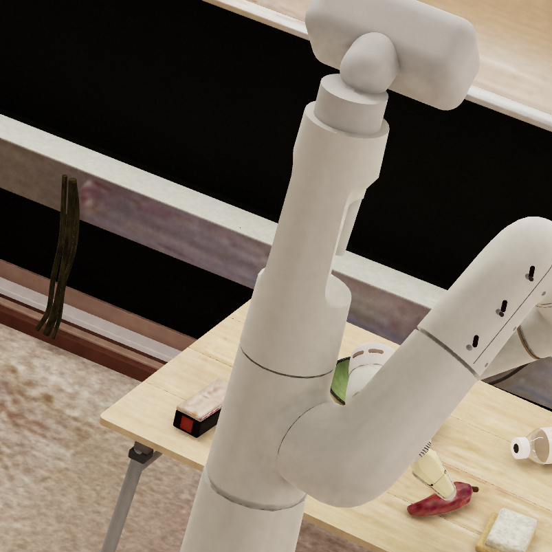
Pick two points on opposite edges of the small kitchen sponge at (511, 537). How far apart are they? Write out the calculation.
Physical size ≈ 8.0 cm
Opposite edges: (484, 527), (530, 544)
Apparent size = √((530 - 484)² + (544 - 527)²) = 49 px
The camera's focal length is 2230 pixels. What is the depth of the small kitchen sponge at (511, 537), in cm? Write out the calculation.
Depth = focal length × physical size / apparent size = 2230 × 8.0 / 49 = 364.1 cm
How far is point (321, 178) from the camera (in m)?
2.94
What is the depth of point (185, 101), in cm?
448.3
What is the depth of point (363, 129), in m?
2.93
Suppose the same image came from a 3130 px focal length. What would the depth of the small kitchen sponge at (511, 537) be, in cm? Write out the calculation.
Depth = focal length × physical size / apparent size = 3130 × 8.0 / 49 = 511.0 cm
